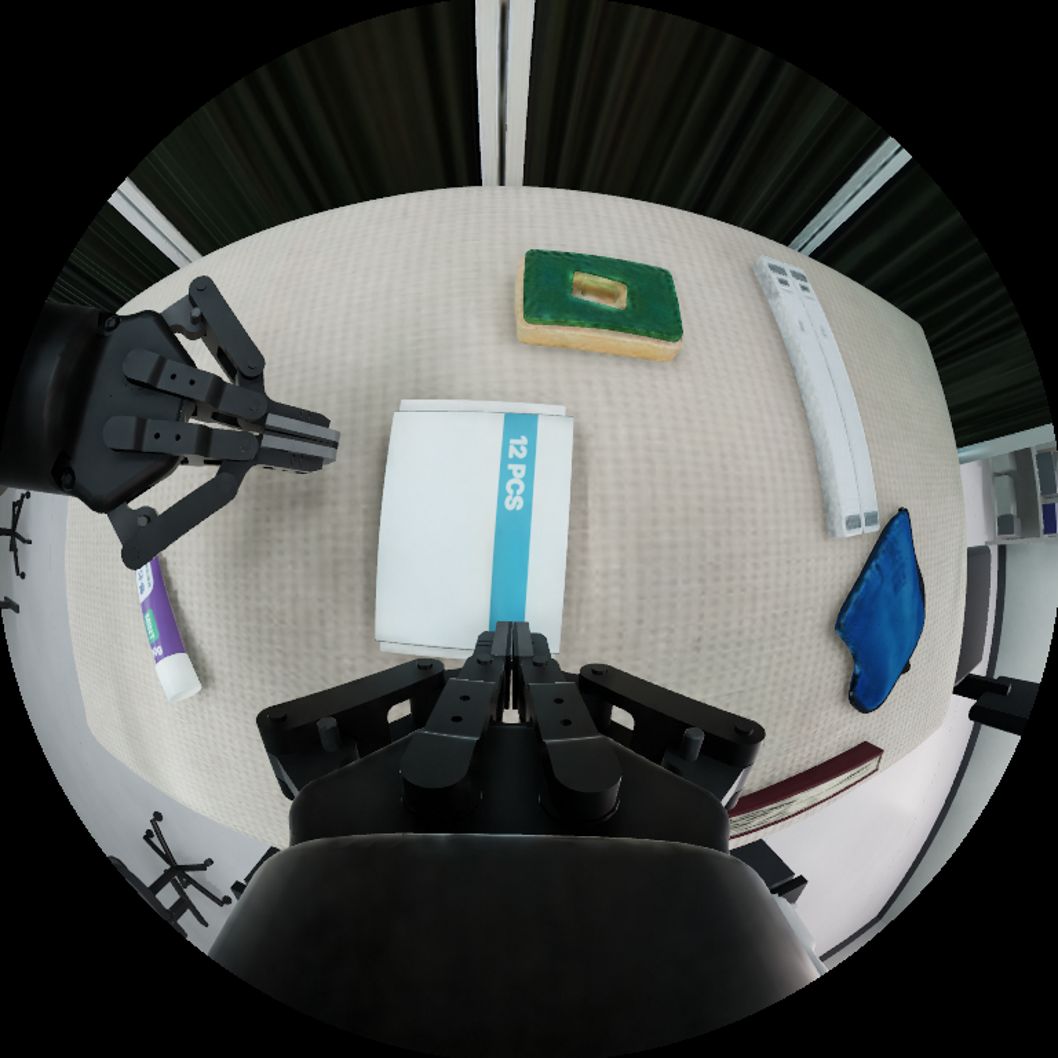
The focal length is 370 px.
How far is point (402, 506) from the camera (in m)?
0.179
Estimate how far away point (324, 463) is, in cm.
15.8
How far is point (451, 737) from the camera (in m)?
0.061
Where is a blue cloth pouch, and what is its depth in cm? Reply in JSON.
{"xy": [887, 595], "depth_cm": 21.0}
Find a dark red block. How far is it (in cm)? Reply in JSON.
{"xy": [836, 776], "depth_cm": 19.3}
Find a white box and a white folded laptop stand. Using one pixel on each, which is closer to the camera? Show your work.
White box: pixel (504, 518), depth ≈ 18.2 cm
White folded laptop stand: pixel (838, 426), depth ≈ 21.7 cm
Depths: 18.2 < 21.7
Answer: white box
